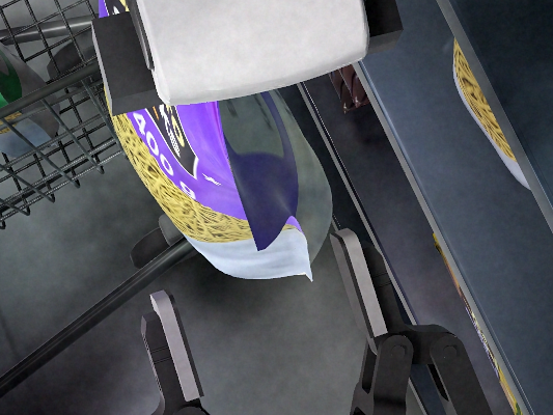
What's the length of the vector from the wire shopping cart located at 68,60 to the spot at 188,382? Answer: Approximately 1.566 metres.
Check whether the distance from the camera to the wire shopping cart located at 68,60 is below 6 metres. Answer: Yes.
How far is it from the spot at 435,169 over to the spot at 534,335? Answer: Approximately 0.127 metres.
In this photo, does the spot at 435,169 lie less than 3 metres from the point the shot was taken from? Answer: Yes.
